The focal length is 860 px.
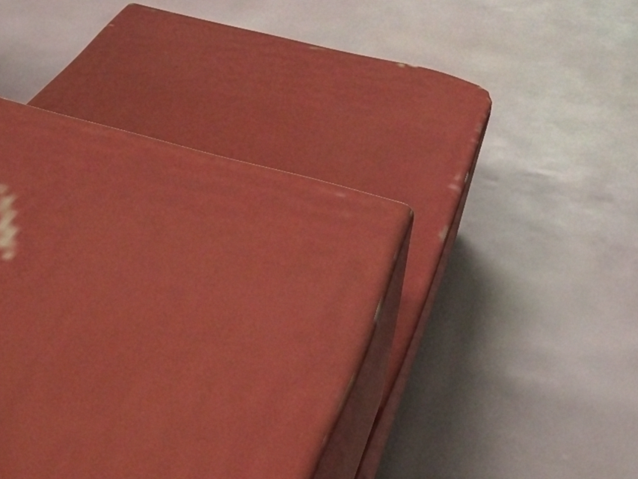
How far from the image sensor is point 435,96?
235 mm

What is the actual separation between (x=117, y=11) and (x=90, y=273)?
26.9 cm

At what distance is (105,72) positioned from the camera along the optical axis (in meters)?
0.235

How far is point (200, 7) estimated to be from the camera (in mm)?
365

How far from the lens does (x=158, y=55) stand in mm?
243

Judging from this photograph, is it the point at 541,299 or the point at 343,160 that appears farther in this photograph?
the point at 541,299

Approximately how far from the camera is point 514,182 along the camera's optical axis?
29.4 centimetres

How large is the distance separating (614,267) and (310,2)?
17.9 cm

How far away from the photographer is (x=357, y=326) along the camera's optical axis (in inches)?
4.39

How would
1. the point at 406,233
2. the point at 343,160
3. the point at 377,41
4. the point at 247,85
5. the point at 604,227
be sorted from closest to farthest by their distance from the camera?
the point at 406,233 → the point at 343,160 → the point at 247,85 → the point at 604,227 → the point at 377,41

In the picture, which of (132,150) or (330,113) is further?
(330,113)

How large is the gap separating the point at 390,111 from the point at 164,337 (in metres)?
0.135

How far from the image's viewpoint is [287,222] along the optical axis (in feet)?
0.411

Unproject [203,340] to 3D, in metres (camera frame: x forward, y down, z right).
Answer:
(0.109, 0.013, -0.015)

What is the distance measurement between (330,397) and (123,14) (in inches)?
7.35

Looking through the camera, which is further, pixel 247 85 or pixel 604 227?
pixel 604 227

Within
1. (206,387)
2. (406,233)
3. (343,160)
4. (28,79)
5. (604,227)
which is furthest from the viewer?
(28,79)

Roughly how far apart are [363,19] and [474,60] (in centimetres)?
5.1

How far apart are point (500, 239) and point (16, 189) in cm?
17.9

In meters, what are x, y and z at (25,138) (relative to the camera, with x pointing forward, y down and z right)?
(0.136, -0.016, -0.047)

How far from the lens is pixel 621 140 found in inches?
12.35

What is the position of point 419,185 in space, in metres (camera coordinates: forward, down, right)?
(0.209, -0.013, 0.024)

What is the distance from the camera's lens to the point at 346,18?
1.196 feet
